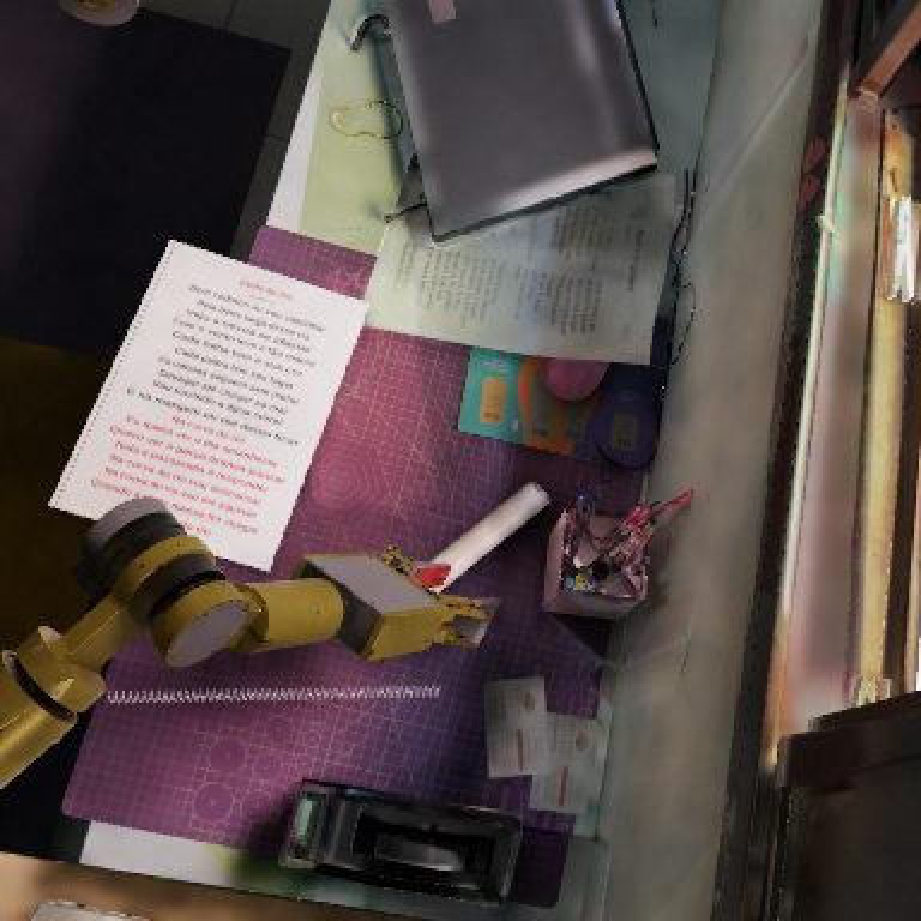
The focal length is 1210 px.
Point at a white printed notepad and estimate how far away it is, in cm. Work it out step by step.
Position in the image: (171, 432)
Endpoints: (113, 368), (316, 445)
Size in pixels = √((316 − 113)² + (445 − 368)²) = 217 px
Real size ≈ 21.0 cm
Depth = focal length × real size ÷ size in pixels = 1210 × 21.0 ÷ 217 = 117.1 cm
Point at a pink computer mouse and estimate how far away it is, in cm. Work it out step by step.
Position in the image: (574, 375)
Endpoints: (544, 377), (599, 381)
Size in pixels = √((599 − 544)² + (381 − 377)²) = 55 px
Real size ≈ 5.7 cm
Depth = focal length × real size ÷ size in pixels = 1210 × 5.7 ÷ 55 = 125.4 cm
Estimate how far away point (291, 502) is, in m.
1.169
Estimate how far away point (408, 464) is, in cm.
121.6
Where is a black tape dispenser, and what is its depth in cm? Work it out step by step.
Position in the image: (461, 857)
Endpoints: (287, 822), (515, 861)
Size in pixels = √((515 − 287)² + (861 − 822)²) = 231 px
Real size ≈ 20.0 cm
Depth = focal length × real size ÷ size in pixels = 1210 × 20.0 ÷ 231 = 104.8 cm
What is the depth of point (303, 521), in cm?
117.4
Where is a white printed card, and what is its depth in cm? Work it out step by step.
Position in the image: (526, 713)
Endpoints: (513, 678), (519, 774)
Size in pixels = √((519 − 513)² + (774 − 678)²) = 96 px
Real size ≈ 9.0 cm
Depth = focal length × real size ÷ size in pixels = 1210 × 9.0 ÷ 96 = 113.4 cm
